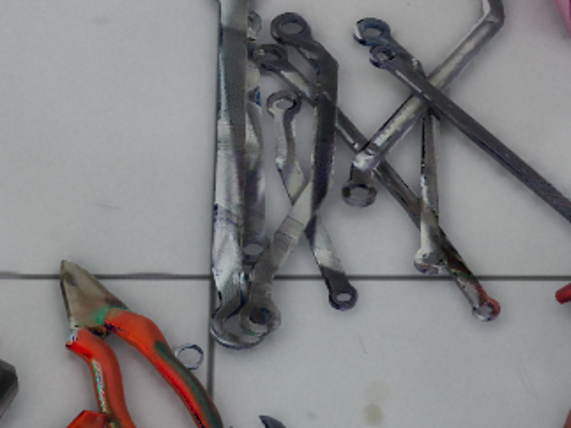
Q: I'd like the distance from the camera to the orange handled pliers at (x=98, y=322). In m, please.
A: approx. 1.95 m
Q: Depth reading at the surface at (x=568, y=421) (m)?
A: approx. 1.89 m
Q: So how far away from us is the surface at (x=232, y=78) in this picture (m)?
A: approx. 2.06 m
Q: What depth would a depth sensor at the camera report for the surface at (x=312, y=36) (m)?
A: approx. 2.07 m
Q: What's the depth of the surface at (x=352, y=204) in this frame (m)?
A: approx. 1.99 m
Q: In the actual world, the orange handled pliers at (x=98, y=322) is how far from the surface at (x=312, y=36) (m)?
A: approx. 0.26 m
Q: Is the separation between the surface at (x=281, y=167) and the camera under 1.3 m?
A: no
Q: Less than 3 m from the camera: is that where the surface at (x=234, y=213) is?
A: yes
